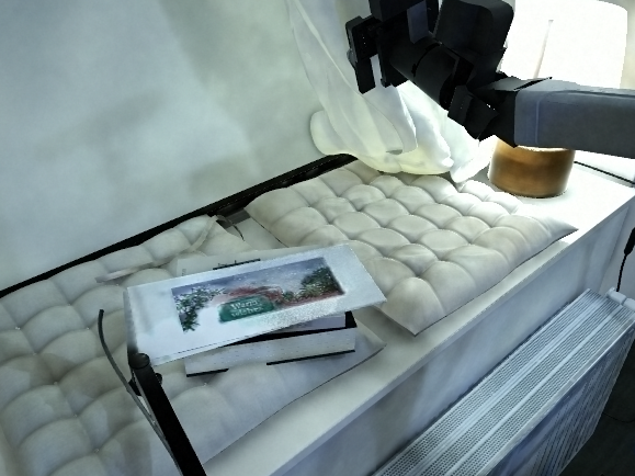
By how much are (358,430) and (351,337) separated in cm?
16.5

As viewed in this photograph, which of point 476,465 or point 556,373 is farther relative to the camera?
point 556,373

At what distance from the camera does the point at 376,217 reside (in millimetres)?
1037

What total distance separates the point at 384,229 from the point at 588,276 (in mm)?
571

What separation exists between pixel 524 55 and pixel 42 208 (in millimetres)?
841

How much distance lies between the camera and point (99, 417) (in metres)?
0.668

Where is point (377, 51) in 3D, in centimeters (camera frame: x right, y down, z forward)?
(7.2, -22.4, 69.9)

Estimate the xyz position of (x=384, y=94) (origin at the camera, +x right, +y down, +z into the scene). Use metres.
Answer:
(0.100, -0.215, 0.879)

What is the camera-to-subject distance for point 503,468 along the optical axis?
971 millimetres

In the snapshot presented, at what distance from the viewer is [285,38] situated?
1008 mm

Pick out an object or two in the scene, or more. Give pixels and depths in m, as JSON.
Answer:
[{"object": "long narrow box", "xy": [197, 264], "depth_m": 0.782}, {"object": "white rectangular box", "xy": [179, 326], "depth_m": 0.687}]

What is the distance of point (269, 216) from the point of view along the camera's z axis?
1.042m

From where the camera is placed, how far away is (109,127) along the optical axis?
2.804 ft

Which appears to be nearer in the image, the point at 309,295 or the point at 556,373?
the point at 309,295

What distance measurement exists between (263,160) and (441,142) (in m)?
0.327

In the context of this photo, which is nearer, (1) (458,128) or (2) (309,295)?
(2) (309,295)

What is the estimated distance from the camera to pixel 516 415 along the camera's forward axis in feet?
3.287

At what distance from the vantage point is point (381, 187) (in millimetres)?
1120
